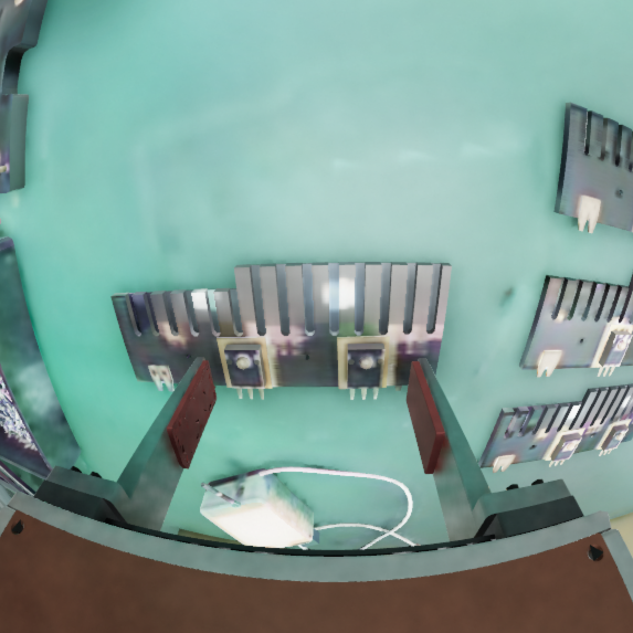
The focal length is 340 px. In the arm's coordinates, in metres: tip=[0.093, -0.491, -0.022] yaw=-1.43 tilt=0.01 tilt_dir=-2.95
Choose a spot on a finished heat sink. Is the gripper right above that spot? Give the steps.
Finished heat sink: pixel (616, 331)
Where the gripper would land: (311, 365)
Gap right in the image ≈ 0.168 m
Gap up in the image ≈ 0.017 m
Image right, in the arm's axes = (cos(yaw), sin(yaw)) = (cos(-1.43), sin(-1.43)) = (0.140, -0.990)
Image up, in the arm's axes = (-sin(yaw), cos(yaw)) = (0.990, 0.140)
Move = gap right × image right + gap up × image up = 0.168 × (0.140, -0.990) + 0.017 × (0.990, 0.140) = (0.040, -0.164) m
Target = tip + move = (0.093, -0.491) + (0.040, -0.164) = (0.133, -0.655) m
Distance to move = √(0.040² + (-0.164)²) = 0.169 m
Lined up (within 0.02 m)? 0.169 ≥ 0.02, so no
